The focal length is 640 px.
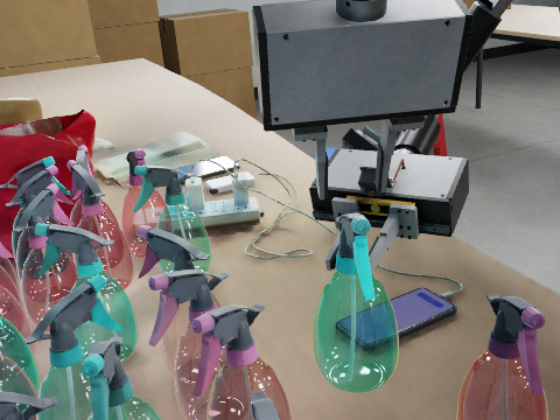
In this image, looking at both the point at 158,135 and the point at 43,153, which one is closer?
the point at 43,153

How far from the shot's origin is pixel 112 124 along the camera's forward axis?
1835 mm

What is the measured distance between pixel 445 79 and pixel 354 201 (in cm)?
20.6

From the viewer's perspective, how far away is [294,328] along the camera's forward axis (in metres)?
0.883

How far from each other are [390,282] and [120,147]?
0.931 meters

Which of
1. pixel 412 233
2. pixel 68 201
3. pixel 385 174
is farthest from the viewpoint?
pixel 68 201

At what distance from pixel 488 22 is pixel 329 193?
55.3 centimetres

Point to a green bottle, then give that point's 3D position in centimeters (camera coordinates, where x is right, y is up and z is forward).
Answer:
(362, 363), at (7.8, -14.6, 61.0)

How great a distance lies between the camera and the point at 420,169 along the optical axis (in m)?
0.681

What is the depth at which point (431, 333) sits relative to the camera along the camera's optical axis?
33.29 inches

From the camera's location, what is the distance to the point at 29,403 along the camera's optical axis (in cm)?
50.7

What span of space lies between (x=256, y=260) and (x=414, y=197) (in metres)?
0.483

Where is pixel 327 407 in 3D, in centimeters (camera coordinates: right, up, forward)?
(5.4, -22.4, 72.8)

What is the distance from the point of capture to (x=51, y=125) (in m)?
1.153

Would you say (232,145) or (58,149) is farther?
(232,145)

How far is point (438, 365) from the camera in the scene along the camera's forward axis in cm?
78.1

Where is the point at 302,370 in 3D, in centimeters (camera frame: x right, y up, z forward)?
(2.8, -19.8, 79.5)

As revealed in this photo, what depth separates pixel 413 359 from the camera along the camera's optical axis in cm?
79.6
